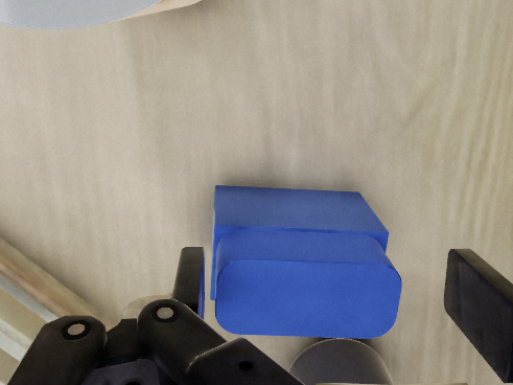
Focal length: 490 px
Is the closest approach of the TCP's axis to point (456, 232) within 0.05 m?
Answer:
no
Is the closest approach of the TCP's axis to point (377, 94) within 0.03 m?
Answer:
no
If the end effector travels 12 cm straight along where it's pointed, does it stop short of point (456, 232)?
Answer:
no
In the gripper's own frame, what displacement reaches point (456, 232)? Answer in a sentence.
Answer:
The hand-frame displacement from the fingertips to point (456, 232) is 2.8 in right, 0.4 in down and 1.9 in forward.
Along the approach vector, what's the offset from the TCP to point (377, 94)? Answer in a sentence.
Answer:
The along-axis distance from the fingertips to point (377, 94) works out to 1.7 in.
